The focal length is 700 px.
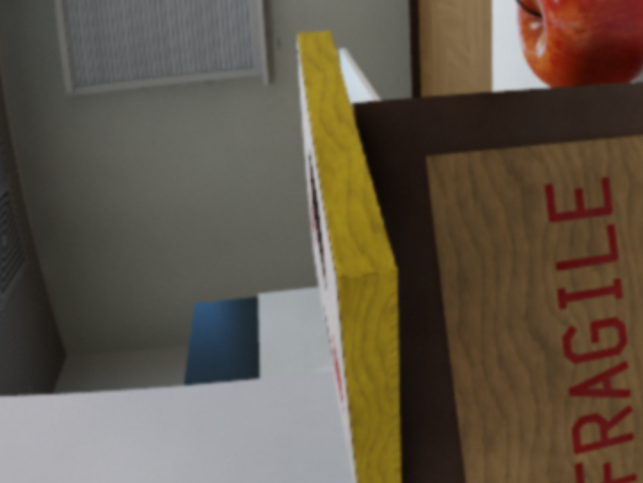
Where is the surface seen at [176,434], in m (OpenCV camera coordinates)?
(-0.143, 0.186, 0.652)

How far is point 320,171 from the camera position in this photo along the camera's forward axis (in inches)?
8.55

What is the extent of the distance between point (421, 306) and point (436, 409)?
0.039m

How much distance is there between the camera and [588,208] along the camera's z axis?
0.827 feet

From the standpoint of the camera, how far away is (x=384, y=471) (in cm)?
23.6

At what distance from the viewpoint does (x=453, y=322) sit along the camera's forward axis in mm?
250

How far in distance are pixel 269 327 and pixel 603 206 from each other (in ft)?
5.724

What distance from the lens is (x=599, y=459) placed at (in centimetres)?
25.3

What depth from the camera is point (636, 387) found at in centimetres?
25.3

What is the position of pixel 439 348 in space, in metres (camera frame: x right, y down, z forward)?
(0.042, 0.040, 0.250)

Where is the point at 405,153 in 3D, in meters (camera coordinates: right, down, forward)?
(0.030, -0.032, 0.249)

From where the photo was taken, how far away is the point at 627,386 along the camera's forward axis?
253mm

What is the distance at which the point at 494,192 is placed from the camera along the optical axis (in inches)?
9.87

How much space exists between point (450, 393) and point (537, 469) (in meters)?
0.048

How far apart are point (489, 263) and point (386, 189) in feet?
0.154

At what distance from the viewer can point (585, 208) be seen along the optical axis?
0.252m
